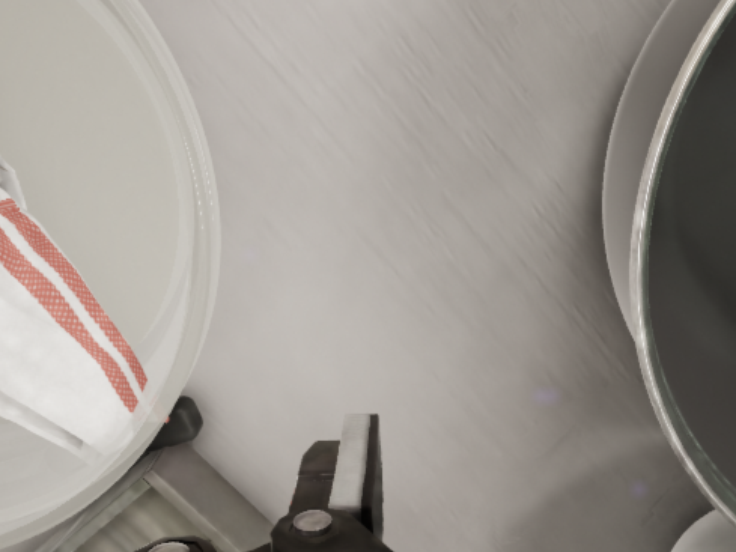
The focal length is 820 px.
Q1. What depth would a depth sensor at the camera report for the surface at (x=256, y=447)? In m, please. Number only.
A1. 0.388

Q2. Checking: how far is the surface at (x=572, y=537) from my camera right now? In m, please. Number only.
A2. 0.389

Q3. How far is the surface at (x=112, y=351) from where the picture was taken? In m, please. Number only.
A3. 0.317

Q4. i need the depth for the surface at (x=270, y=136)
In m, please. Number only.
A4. 0.345

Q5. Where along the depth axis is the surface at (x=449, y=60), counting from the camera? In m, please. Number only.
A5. 0.330

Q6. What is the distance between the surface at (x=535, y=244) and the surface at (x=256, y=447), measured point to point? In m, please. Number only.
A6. 0.161

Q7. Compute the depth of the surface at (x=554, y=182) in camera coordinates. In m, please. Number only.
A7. 0.340

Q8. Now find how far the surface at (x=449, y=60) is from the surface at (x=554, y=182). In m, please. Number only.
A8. 0.066

